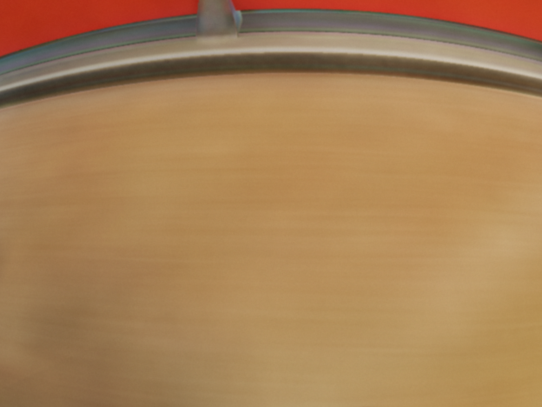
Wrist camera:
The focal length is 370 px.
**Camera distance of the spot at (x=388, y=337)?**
11.2 inches.

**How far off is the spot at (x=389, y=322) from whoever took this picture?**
11.5 inches.

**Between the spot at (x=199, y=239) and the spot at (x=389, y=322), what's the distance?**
7.5 inches.

